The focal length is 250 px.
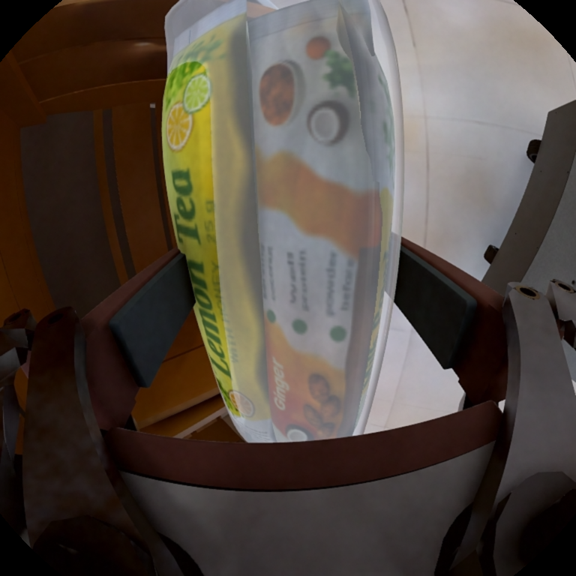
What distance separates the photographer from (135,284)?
58mm

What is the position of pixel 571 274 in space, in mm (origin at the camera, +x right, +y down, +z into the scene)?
(570, -26, 271)

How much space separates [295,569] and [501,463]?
17 mm

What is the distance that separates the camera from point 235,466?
0.02 meters

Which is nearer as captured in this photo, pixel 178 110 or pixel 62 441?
pixel 62 441

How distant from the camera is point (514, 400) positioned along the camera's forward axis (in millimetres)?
16

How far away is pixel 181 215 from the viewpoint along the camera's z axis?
7.5cm

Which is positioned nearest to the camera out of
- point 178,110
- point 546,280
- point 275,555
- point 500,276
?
point 275,555

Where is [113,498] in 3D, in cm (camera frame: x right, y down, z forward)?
(-1.2, 1.5, 1.0)

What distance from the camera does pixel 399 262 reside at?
0.08m

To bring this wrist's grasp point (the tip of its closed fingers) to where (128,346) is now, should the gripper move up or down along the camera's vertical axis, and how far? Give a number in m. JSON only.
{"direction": "down", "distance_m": 0.028}

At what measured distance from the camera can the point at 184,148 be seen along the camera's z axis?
0.208ft

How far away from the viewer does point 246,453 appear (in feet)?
0.06

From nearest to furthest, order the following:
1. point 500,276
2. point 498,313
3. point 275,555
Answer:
point 275,555 → point 498,313 → point 500,276

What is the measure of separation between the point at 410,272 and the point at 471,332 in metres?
0.03

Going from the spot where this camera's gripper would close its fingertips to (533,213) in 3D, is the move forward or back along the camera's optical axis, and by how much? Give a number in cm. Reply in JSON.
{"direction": "forward", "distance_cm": 23.2}

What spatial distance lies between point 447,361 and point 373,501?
0.158 feet

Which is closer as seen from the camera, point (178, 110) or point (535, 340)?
point (535, 340)

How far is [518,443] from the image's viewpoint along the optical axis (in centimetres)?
1.1

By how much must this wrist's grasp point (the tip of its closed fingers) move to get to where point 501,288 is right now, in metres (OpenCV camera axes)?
(0.473, 0.017, 0.309)

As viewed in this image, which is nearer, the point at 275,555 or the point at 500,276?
the point at 275,555

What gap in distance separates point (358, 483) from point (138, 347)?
0.05 m

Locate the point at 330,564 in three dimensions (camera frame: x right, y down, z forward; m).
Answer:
(0.003, 0.019, 0.010)

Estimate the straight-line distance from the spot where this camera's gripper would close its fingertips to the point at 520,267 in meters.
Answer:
0.54

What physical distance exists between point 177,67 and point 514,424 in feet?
0.37

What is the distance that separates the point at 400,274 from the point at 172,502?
0.08 meters

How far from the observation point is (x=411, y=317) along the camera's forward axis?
0.07 metres
